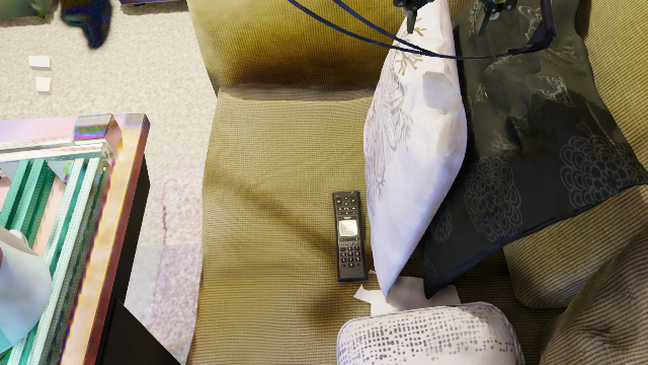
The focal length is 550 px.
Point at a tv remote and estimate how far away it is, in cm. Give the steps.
Location: (352, 259)
Endpoints: (336, 237), (363, 235)
Apparent span = √((363 − 336)² + (237 − 235)²) = 27 px
Physical span ≈ 5.1 cm
Distance = focal length × physical span / apparent span = 550 × 5.1 / 27 = 103.9 cm
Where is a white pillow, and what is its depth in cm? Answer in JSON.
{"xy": [410, 97], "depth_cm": 78.0}
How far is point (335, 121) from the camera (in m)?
1.239
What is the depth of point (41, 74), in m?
2.006
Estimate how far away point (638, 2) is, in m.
0.804
